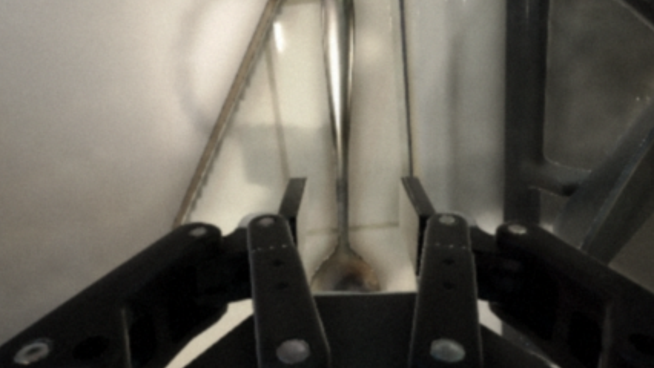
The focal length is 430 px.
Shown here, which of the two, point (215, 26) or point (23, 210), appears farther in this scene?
point (23, 210)

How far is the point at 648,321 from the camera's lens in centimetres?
8.5

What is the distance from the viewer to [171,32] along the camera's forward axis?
16.7 cm

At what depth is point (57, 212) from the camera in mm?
200

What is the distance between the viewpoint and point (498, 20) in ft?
0.61

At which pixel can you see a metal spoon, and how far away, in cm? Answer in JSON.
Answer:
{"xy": [352, 276], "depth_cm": 23.0}

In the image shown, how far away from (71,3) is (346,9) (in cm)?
10.7

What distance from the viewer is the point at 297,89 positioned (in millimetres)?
193

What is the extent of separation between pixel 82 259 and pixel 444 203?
6.91 inches

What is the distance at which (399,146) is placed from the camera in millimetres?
203

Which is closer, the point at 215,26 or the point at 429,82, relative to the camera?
the point at 215,26

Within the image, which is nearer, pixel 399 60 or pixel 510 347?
pixel 510 347

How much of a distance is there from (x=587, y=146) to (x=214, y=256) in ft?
0.72

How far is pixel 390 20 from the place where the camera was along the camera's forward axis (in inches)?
7.09

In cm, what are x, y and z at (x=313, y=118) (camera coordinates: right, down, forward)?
(-0.5, -3.1, 19.8)

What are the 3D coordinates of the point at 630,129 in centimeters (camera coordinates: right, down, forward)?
(12.5, -2.3, 17.2)

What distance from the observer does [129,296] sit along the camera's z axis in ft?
0.32

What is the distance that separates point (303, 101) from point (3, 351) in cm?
13.9
